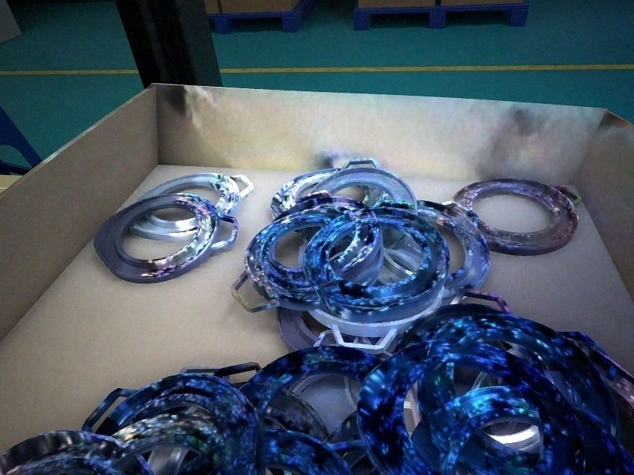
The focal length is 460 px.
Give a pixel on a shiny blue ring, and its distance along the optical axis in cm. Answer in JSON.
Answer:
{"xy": [437, 263], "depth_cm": 21.3}

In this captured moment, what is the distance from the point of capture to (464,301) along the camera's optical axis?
0.225m

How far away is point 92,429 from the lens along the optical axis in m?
0.190

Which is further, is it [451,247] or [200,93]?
[200,93]

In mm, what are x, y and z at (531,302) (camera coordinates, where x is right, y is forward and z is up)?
(105, 221, -32)

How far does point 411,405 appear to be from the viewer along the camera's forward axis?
0.166 m

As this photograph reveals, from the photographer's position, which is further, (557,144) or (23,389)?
(557,144)

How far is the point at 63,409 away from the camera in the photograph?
19.8cm

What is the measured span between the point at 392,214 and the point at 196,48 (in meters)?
0.634

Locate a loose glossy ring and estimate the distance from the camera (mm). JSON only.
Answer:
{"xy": [563, 234], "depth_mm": 252}

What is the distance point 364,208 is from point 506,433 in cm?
12.7

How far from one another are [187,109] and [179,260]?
0.131 meters

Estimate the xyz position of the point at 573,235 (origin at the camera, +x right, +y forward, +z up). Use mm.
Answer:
(143, 253, 1)

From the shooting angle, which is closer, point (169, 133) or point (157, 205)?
point (157, 205)

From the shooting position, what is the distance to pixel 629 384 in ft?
0.567

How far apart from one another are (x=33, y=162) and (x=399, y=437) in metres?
1.672

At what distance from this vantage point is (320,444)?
153 millimetres

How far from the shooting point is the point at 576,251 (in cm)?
24.6

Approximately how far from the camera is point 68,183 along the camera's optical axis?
0.264 meters
